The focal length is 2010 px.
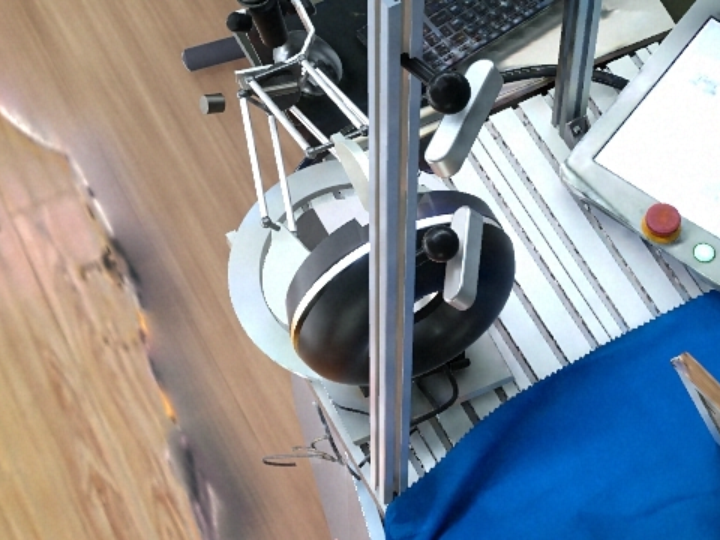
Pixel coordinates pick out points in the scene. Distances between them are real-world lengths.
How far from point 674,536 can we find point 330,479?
589 millimetres

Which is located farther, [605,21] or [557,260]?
[605,21]

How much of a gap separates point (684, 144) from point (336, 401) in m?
0.499

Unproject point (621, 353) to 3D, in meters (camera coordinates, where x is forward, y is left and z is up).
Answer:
(2.192, -0.285, -0.091)

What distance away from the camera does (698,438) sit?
2.147 m

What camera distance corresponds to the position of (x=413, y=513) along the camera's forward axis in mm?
2073

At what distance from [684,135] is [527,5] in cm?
27.0

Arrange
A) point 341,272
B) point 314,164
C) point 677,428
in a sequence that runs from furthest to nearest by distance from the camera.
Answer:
point 314,164, point 677,428, point 341,272

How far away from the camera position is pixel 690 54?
234.0 centimetres

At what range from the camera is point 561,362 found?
2.206 metres

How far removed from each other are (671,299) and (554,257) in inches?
5.44

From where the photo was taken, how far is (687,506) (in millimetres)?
2108

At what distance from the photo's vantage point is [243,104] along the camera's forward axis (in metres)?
2.185

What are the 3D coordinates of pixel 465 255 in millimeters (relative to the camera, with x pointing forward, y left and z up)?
(1729, -91, 12)

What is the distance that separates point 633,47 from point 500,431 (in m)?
0.558

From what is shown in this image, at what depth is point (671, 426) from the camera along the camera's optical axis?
7.068 ft

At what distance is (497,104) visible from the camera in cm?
238.0

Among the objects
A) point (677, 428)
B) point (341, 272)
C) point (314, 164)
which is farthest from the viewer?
point (314, 164)

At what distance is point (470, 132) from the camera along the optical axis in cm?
142.6

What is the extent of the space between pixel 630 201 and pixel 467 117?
851 millimetres

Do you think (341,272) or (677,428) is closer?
(341,272)

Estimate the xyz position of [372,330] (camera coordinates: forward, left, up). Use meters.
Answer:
(1.824, -0.012, -0.055)

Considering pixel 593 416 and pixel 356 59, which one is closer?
pixel 593 416
